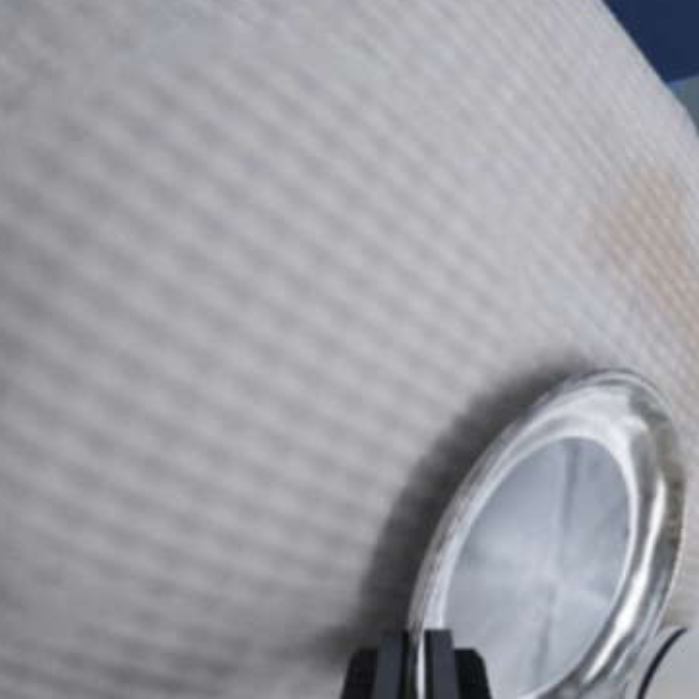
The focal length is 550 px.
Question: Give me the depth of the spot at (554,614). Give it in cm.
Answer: I'd estimate 16.3 centimeters.

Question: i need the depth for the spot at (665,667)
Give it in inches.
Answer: 7.6 inches from the camera.

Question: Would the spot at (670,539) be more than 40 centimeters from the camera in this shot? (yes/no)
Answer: No.

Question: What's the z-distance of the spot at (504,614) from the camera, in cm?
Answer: I'd say 15.0 centimeters.

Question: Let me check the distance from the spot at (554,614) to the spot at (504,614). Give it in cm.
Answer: They're about 2.7 centimeters apart.

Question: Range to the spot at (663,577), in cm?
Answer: It's 18.6 centimeters away.

